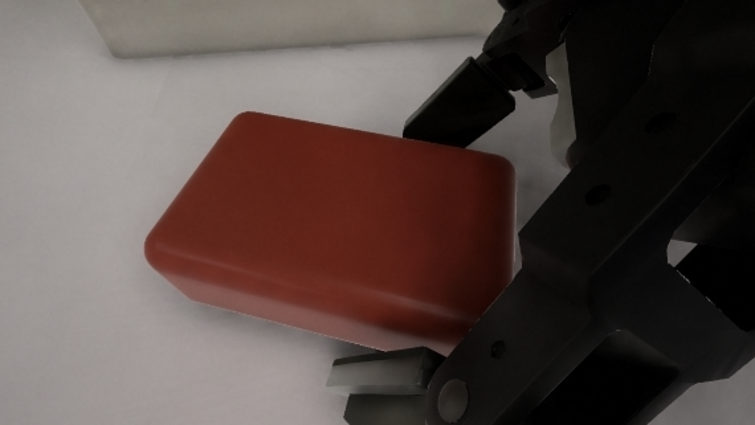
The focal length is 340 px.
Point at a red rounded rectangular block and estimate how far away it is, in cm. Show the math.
Pixel: (290, 213)
Edges: (169, 204), (513, 265)
Size in the image = √((513 − 169)² + (265 − 204)²) = 349 px
Actual size ≈ 9.4 cm
Depth = focal length × actual size / size in the image = 340 × 9.4 / 349 = 9.2 cm
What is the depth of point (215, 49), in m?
0.197
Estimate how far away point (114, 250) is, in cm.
12.7
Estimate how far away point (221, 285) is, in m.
0.087
